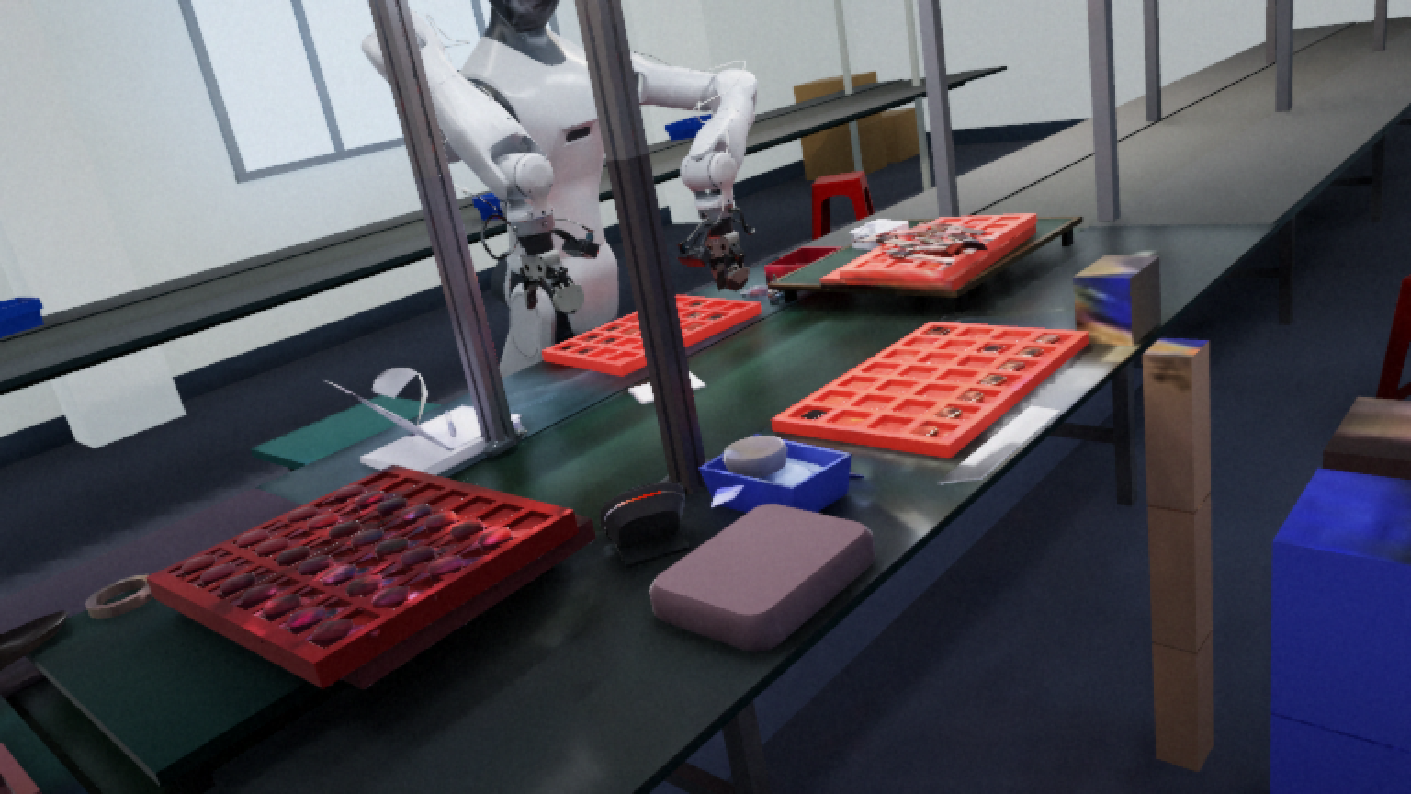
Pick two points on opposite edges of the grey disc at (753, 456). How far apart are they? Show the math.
Physical size ≈ 8.0 cm
Edges: (723, 456), (785, 456)
Size in pixels = 785 - 723 = 62 px
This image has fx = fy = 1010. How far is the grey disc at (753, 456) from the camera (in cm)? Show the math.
Depth = focal length × physical size / size in pixels = 1010 × 8.0 / 62 = 130.3 cm
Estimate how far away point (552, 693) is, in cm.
100.5
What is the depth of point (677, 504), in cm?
122.8
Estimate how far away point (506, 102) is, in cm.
205.9
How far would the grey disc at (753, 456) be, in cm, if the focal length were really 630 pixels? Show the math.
Depth = focal length × physical size / size in pixels = 630 × 8.0 / 62 = 81.3 cm
